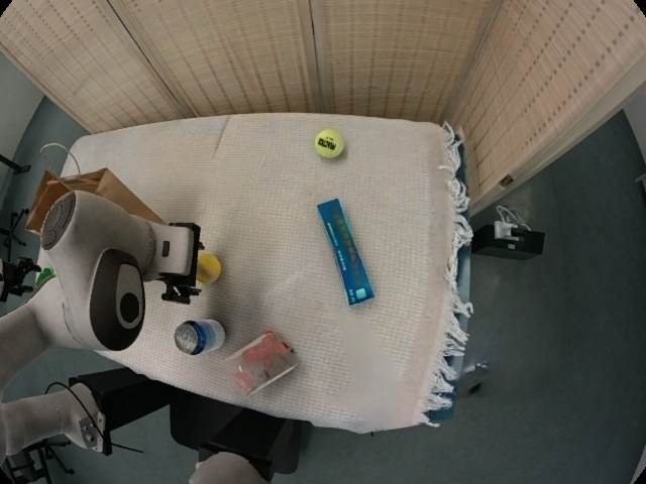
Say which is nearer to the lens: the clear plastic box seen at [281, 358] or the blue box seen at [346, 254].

The closer one is the clear plastic box.

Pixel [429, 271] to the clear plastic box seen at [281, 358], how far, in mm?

The distance is about 343 mm.

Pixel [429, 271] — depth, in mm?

Around 539 mm.

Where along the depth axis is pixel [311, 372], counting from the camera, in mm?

The depth is 506 mm.

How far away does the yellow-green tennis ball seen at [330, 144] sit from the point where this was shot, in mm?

Close to 559 mm.

